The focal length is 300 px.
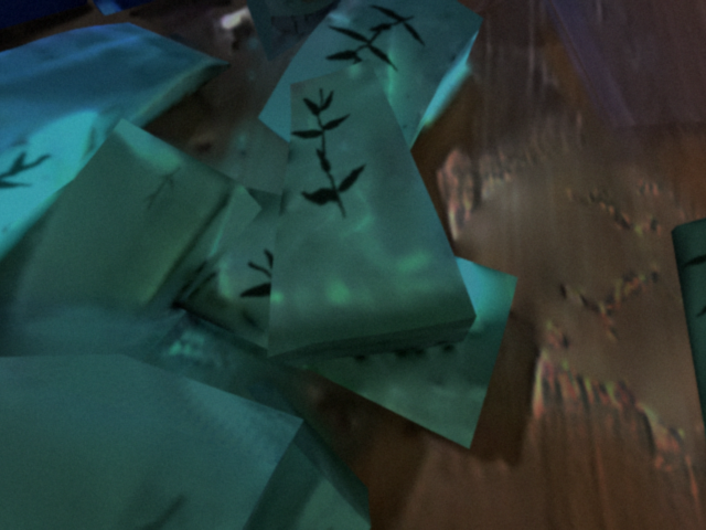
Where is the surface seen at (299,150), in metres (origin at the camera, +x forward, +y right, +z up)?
(0.108, -0.018, 0.040)

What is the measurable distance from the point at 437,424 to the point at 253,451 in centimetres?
5.4

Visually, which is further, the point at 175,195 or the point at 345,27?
the point at 345,27

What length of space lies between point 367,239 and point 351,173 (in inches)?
0.99

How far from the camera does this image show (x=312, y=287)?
7.8 cm

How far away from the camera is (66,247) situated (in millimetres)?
89

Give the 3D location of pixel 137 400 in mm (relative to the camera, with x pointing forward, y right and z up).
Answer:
(55, -38, -24)

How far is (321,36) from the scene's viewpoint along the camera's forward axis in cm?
12.8

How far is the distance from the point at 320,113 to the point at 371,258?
2.78 inches

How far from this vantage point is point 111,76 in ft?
0.369

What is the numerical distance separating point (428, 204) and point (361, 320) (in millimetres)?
35

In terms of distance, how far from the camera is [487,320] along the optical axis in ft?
0.290

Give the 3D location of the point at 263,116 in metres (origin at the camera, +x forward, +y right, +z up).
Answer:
(0.135, -0.039, 0.065)

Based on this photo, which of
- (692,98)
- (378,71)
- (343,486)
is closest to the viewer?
(343,486)

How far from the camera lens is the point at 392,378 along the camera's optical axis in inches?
3.52

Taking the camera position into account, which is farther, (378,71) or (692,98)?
(692,98)

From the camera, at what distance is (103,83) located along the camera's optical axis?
11.0 cm

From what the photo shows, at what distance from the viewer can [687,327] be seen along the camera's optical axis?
12.7 cm

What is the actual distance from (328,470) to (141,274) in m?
0.075

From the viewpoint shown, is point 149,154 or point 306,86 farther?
point 306,86

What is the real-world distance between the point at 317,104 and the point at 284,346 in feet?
0.308

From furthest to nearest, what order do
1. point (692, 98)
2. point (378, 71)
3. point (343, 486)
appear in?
point (692, 98)
point (378, 71)
point (343, 486)

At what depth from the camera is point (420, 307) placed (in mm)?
69
